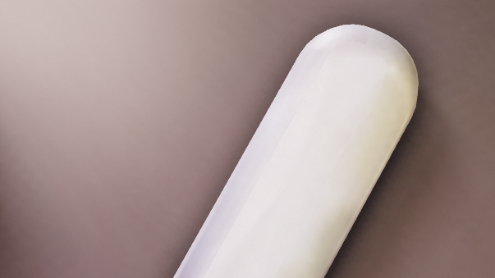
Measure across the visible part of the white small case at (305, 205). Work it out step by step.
Physical span ≈ 2.3 cm
Opposite edges: (235, 166), (350, 230)
Span in the image = √((350 - 235)² + (230 - 166)²) = 132 px
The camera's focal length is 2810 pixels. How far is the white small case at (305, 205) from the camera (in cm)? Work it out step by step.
Depth = focal length × physical span / span in the image = 2810 × 2.3 / 132 = 49.0 cm
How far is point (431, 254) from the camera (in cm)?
51.1
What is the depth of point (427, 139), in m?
0.519
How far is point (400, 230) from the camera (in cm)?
51.3
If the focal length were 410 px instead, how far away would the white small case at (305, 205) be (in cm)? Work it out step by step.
Depth = focal length × physical span / span in the image = 410 × 2.3 / 132 = 7.1 cm
